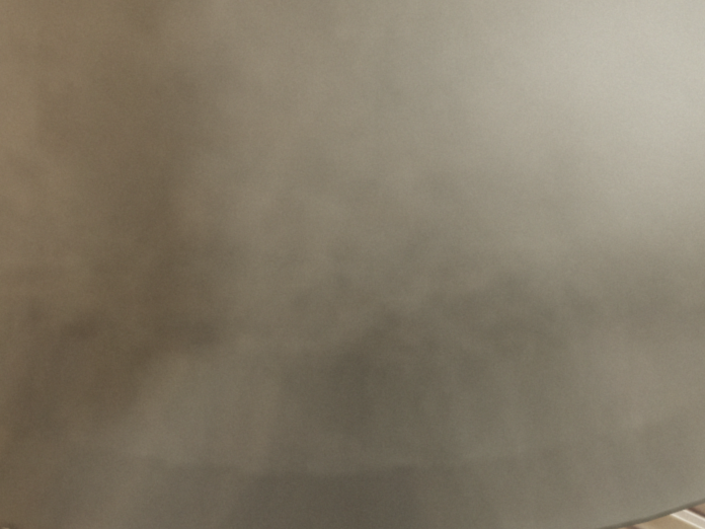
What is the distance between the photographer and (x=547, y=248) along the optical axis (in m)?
0.038

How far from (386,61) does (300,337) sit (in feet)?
0.059

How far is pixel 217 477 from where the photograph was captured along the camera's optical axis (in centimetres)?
4.4

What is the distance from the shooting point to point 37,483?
4.4cm

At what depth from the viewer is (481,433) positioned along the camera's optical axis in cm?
4.3

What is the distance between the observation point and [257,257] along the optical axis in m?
0.037

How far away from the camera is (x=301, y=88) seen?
35 millimetres

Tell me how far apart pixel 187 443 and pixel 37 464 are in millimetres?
11

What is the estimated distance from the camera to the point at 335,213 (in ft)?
0.119

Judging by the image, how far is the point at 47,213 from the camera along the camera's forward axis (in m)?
0.036

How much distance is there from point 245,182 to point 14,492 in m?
0.029

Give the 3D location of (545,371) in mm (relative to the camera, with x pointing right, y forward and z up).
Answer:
(13, 41, -7)

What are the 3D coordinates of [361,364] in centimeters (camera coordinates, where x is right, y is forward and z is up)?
(0.1, 4.0, -0.7)

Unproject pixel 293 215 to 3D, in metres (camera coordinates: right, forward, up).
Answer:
(-0.004, 0.036, 0.003)

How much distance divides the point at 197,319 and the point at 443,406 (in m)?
0.018

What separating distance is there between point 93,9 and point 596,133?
1.19 inches

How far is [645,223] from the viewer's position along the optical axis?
0.038m

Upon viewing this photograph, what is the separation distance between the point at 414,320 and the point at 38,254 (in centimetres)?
2.4
